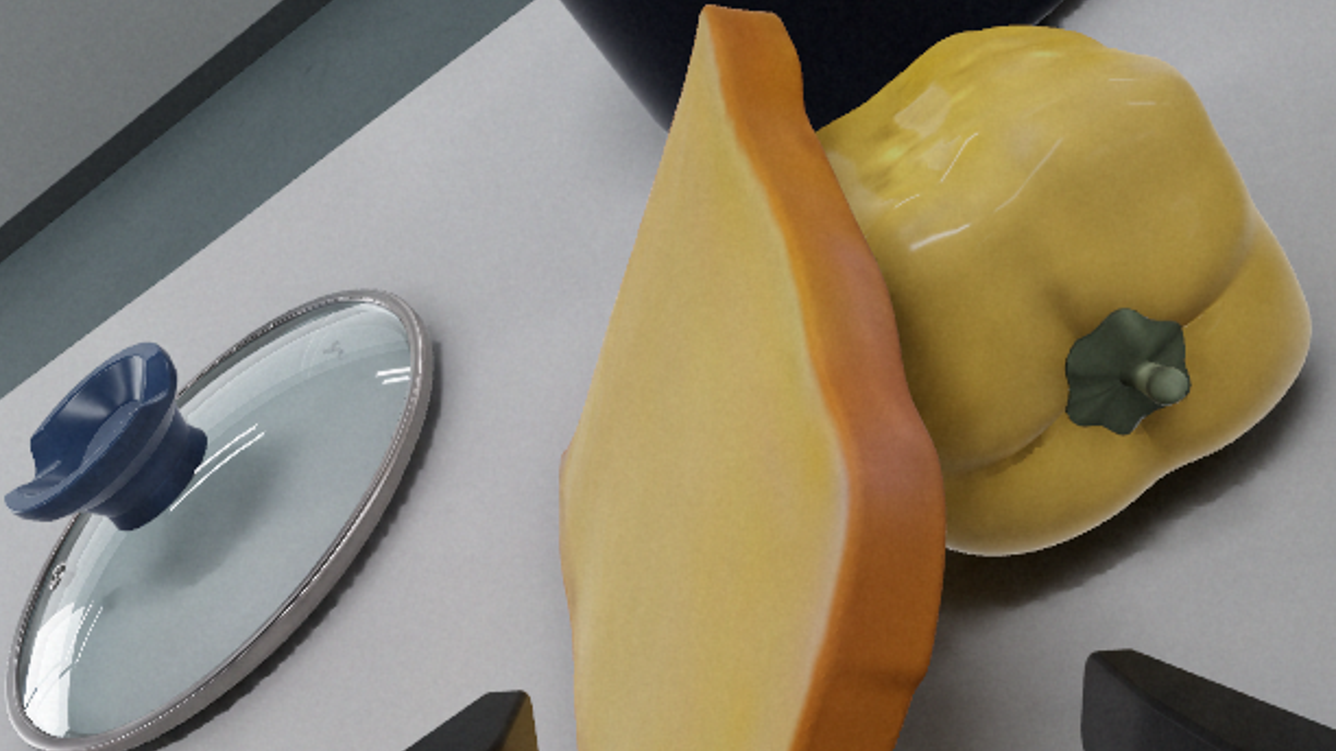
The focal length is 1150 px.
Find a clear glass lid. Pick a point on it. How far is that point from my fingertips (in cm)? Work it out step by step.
Where the fingertips would meet: at (809, 723), depth ≈ 11.1 cm
Clear glass lid: at (302, 404), depth ≈ 33.2 cm
Forward = object depth - fingertip depth = 33.2 - 11.1 = 22.1 cm
Right of the fingertips ≈ -13.0 cm
Down from the fingertips ≈ -5.8 cm
Total distance = √(forward² + right² + down²) = √(22.1² + (-13.0)² + (-5.8)²) = 26.3 cm
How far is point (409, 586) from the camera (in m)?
0.29
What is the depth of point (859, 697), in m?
0.12
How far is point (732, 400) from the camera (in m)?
0.15
